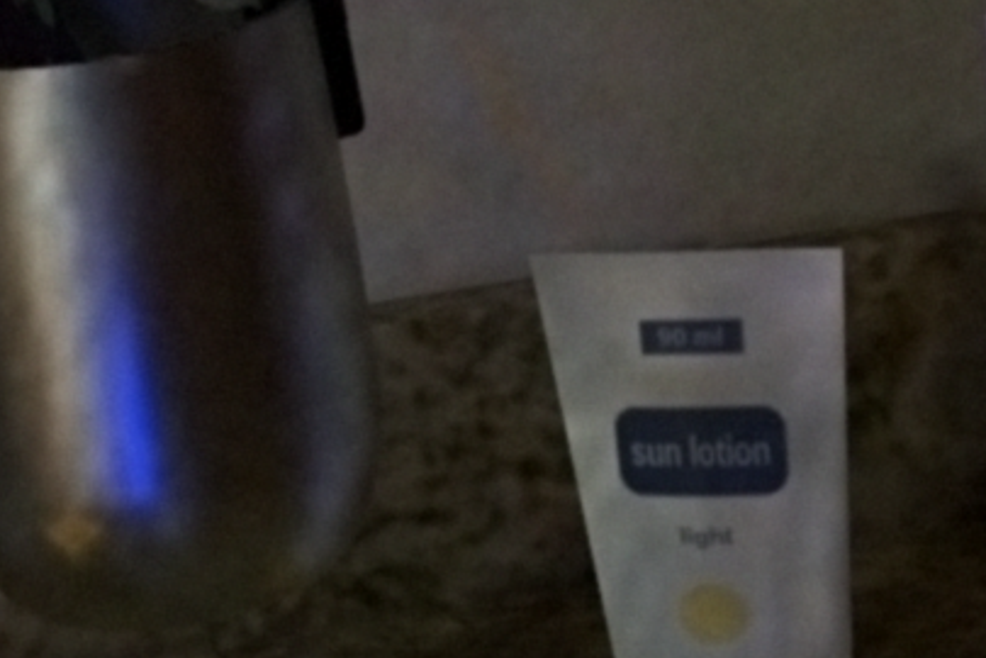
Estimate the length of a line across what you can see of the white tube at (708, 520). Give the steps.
Physical size ~ 4.9 cm
Edges: (586, 523), (849, 517)
Size in the image = sqrt((849 - 586)**2 + (523 - 517)**2) = 263 px
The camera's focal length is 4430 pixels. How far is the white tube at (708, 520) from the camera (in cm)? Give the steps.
Depth = focal length * physical size / size in the image = 4430 * 4.9 / 263 = 82.5 cm
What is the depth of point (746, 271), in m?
0.811
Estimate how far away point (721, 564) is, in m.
0.818
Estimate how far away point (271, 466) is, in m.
0.787
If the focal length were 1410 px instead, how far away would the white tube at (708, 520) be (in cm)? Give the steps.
Depth = focal length * physical size / size in the image = 1410 * 4.9 / 263 = 26.3 cm
